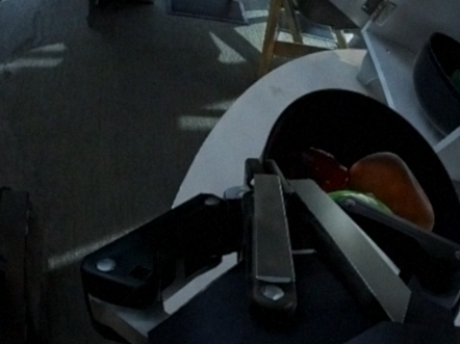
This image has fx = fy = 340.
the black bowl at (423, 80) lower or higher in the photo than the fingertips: higher
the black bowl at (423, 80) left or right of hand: right
